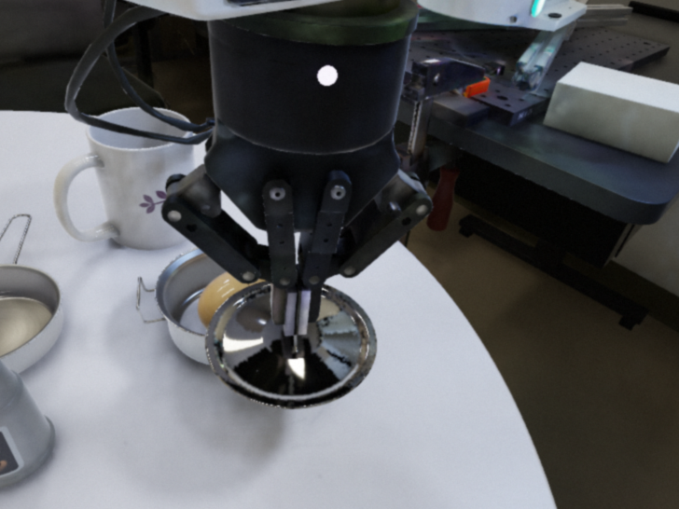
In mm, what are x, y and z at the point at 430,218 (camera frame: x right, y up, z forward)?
(100, 40, 541)

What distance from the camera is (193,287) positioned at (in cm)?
38.9

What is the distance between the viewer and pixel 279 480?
0.931 ft

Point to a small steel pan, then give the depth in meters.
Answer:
[22,302], 0.367 meters

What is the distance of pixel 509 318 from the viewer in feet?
4.850

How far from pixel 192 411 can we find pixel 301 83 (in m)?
0.233

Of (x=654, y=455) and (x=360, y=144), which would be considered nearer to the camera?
(x=360, y=144)

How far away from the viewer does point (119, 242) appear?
0.430 meters

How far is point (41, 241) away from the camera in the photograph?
0.424 meters

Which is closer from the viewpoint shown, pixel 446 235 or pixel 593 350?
pixel 593 350

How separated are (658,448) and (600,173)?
3.652ft

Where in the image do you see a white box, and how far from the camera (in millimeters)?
(650, 111), 394 millimeters

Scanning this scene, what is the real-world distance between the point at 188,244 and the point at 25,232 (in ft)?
0.416

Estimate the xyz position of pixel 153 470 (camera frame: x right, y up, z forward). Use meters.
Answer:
(-0.107, -0.124, 0.281)

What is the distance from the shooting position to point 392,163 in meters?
0.215

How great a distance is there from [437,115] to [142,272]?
0.287 m

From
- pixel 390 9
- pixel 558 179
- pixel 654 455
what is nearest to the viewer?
pixel 390 9

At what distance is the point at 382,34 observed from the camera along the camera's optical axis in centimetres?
15.4

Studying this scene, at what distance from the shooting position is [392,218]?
23.4cm
